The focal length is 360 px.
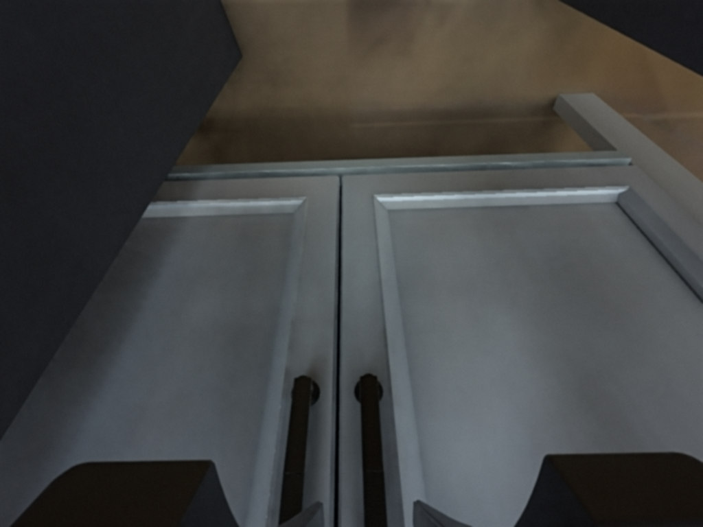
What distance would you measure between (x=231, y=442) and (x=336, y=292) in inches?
4.71

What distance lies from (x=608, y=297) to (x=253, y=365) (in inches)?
10.38

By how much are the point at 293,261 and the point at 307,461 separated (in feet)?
0.504

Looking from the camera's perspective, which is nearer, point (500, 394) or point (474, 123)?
point (500, 394)

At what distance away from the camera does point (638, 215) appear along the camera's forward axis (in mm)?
327

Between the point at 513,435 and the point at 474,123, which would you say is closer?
the point at 513,435

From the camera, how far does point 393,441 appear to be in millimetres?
197

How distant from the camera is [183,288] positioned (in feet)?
0.954

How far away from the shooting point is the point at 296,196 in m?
0.359

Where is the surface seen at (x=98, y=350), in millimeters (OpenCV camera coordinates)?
(-177, 61, 253)

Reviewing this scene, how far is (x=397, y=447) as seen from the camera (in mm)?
194

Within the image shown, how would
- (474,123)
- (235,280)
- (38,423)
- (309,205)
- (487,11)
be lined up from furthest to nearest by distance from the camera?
1. (474,123)
2. (487,11)
3. (309,205)
4. (235,280)
5. (38,423)

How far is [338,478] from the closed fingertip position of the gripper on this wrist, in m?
0.062

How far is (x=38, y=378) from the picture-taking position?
163 millimetres

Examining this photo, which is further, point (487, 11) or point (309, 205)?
point (487, 11)

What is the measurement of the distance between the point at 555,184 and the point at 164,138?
1.173ft

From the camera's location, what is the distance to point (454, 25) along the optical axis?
0.459 m

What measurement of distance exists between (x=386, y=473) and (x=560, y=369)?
0.432ft

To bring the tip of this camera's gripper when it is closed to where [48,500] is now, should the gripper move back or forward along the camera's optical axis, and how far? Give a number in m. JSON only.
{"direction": "back", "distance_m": 0.097}

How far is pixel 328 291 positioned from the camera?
273 mm

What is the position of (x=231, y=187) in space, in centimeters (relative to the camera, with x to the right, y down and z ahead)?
(-12.5, -7.9, 37.4)

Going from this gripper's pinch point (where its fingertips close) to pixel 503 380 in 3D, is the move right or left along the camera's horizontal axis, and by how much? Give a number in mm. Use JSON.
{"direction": "right", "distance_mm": 90}

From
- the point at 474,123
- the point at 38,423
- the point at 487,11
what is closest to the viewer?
the point at 38,423

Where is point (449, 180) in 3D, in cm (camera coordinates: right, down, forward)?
(10.0, -8.6, 37.1)

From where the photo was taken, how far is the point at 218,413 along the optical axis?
0.721 ft

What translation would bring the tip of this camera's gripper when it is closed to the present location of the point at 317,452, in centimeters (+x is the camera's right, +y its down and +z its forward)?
(-2.5, 0.7, 5.7)

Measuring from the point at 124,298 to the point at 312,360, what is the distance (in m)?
0.167
